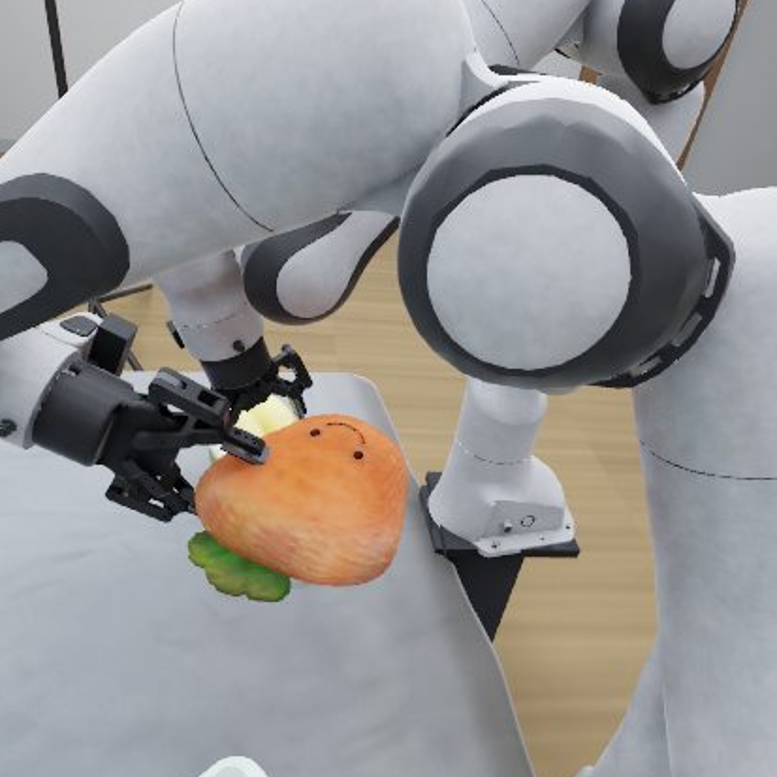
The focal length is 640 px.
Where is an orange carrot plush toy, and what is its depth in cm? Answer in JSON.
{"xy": [256, 523], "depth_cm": 47.7}
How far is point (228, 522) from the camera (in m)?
0.48
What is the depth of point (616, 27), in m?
0.55
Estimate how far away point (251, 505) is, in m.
0.48
